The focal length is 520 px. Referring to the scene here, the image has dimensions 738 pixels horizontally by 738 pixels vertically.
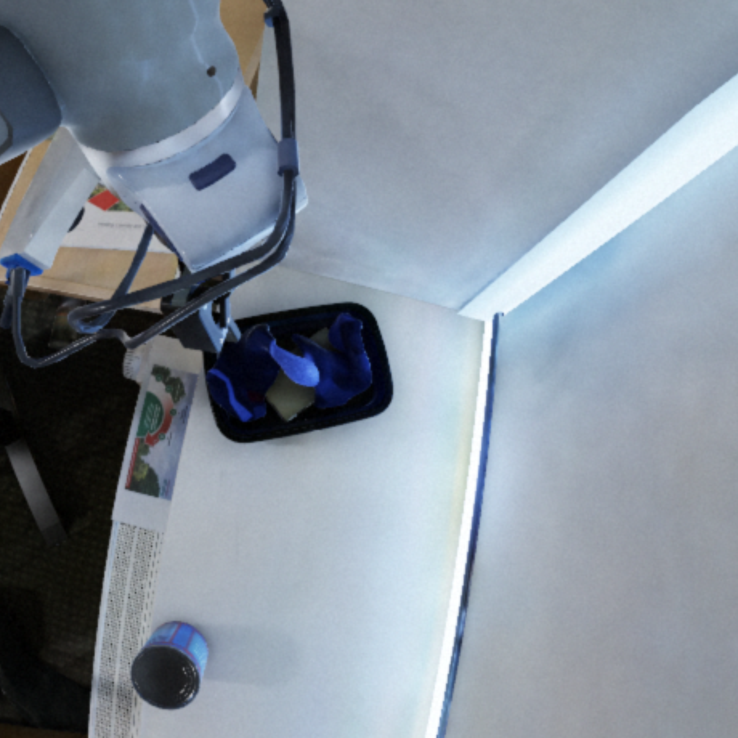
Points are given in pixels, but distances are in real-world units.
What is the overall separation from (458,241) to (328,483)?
1.085 feet

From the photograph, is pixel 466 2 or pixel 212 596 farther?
pixel 212 596

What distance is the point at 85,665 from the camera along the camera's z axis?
1124mm

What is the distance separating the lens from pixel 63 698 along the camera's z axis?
1.040 m

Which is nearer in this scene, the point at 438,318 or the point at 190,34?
the point at 190,34

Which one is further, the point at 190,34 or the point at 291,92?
the point at 291,92

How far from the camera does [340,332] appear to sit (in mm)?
632

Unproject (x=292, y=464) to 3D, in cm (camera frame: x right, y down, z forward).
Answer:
(-9.4, 11.8, 63.5)

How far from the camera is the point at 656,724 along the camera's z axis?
26.2cm

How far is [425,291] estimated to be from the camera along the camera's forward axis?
0.699m

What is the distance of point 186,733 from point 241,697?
0.092 metres

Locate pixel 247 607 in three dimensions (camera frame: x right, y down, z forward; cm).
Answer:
(-14.8, 28.9, 57.8)

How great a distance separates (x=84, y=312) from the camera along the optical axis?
187 mm

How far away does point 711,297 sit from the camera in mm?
323

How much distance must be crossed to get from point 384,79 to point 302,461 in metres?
0.449

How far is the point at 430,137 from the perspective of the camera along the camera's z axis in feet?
1.345

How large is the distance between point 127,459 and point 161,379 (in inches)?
5.42
